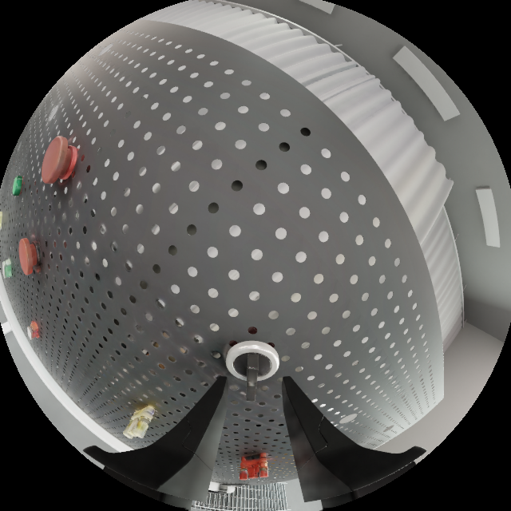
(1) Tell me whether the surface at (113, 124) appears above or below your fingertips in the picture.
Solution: above
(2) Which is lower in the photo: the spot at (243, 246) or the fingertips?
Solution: the fingertips
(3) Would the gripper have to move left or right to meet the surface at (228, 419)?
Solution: left
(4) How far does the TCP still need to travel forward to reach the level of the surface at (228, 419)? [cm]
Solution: 1.9
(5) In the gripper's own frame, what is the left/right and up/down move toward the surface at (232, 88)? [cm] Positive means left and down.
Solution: (+1.3, -16.6)
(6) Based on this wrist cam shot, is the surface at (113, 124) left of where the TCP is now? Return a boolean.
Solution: true
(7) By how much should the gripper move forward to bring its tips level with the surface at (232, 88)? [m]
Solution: 0.022
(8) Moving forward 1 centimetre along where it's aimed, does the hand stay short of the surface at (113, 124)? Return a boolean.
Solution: true
